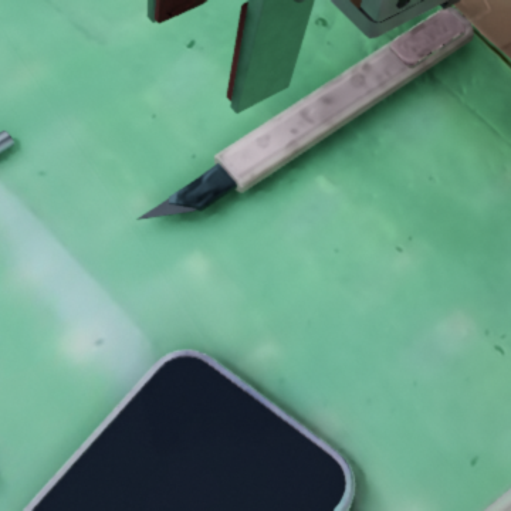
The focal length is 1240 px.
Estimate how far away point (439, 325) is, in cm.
42.0
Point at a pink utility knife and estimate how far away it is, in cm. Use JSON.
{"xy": [327, 112], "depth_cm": 44.5}
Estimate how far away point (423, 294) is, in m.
0.42
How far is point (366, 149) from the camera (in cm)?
45.2
